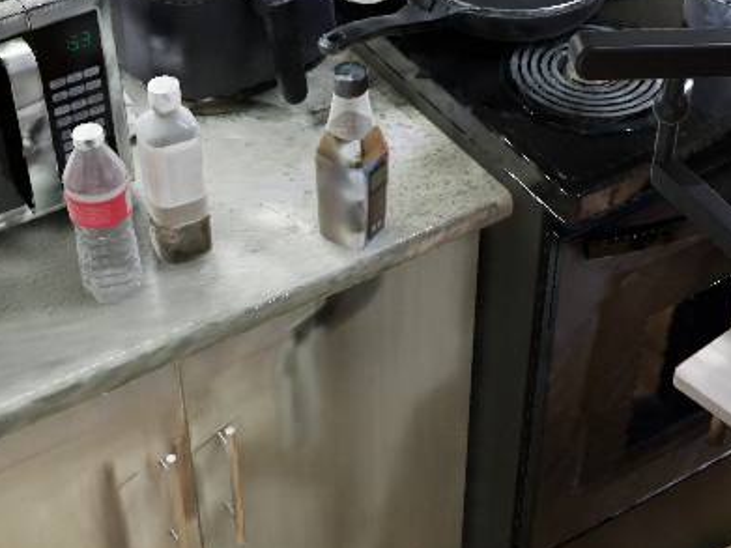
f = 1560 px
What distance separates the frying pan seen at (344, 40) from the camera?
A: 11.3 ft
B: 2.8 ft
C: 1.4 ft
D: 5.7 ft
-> D
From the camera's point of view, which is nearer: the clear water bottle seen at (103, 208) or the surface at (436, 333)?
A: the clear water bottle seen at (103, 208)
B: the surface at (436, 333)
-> A
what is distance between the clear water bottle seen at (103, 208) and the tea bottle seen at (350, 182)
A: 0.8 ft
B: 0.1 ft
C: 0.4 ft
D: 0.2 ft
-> A
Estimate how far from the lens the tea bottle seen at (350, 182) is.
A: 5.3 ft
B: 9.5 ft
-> A
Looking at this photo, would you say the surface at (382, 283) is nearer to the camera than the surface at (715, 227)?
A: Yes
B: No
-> B
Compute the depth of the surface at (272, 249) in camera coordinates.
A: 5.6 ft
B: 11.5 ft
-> A
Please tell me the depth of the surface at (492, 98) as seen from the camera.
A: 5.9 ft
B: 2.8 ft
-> A
